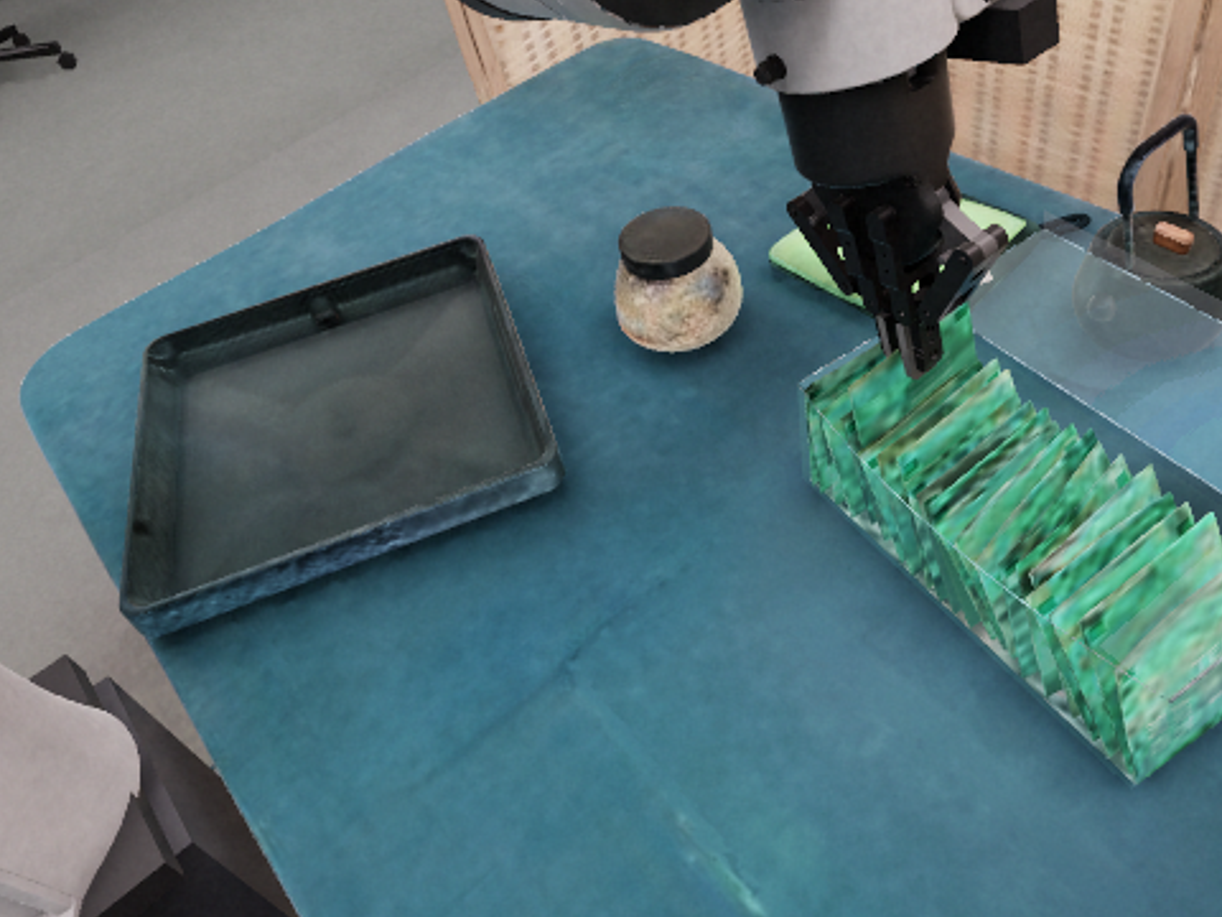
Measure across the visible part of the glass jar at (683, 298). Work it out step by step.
Physical size ≈ 8.9 cm
Edges: (616, 313), (740, 286)
Apparent size = sqrt((740 - 616)^2 + (313 - 286)^2) = 127 px
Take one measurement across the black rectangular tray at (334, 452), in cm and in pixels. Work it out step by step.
Physical size ≈ 28.0 cm
Edges: (130, 497), (524, 355)
Apparent size = sqrt((524 - 130)^2 + (497 - 355)^2) = 419 px
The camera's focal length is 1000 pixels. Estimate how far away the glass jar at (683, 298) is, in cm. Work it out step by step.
Distance from the camera = focal length * physical size / apparent size = 1000 * 8.9 / 127 = 70.1 cm
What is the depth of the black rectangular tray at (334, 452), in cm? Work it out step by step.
Distance from the camera = focal length * physical size / apparent size = 1000 * 28.0 / 419 = 66.8 cm
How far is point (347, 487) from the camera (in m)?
0.68
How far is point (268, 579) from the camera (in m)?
0.61
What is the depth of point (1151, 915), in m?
0.42
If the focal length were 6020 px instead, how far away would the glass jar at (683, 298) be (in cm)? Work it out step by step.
Distance from the camera = focal length * physical size / apparent size = 6020 * 8.9 / 127 = 421.9 cm
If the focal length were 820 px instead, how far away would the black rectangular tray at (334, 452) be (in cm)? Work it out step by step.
Distance from the camera = focal length * physical size / apparent size = 820 * 28.0 / 419 = 54.8 cm
